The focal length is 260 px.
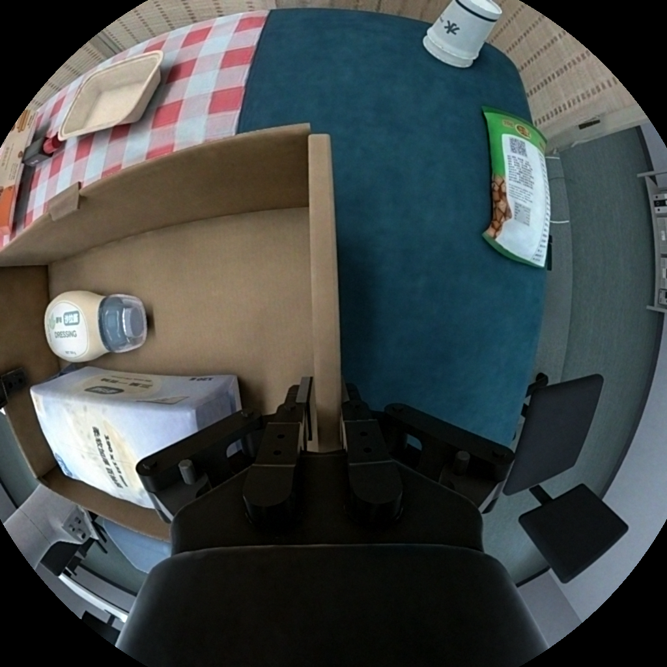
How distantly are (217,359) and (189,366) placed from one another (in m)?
0.030

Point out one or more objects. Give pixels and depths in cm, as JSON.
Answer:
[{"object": "white cup", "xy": [458, 64], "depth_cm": 18.8}, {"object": "cream sauce bottle", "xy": [80, 334], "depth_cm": 16.1}, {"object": "beige food tray", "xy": [133, 112], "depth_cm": 16.9}]

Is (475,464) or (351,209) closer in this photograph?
(475,464)

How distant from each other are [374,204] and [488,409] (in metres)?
0.280

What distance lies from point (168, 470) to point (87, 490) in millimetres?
257

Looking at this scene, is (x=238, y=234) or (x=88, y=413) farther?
(x=238, y=234)

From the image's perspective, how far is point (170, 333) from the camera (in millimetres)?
204

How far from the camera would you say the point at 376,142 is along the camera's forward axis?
221 millimetres

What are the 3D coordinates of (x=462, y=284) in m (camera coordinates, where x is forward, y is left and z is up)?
(0.255, -0.137, 0.053)

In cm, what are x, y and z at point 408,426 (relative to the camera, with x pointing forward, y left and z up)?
(9.5, -2.9, -3.6)

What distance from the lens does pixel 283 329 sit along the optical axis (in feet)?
0.682

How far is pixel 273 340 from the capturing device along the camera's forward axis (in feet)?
0.687

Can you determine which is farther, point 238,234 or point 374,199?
point 374,199

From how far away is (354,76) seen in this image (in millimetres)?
200

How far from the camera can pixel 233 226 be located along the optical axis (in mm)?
189

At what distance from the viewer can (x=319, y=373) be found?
0.362 ft

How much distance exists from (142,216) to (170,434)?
157 mm

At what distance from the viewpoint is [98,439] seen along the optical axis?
0.406 ft
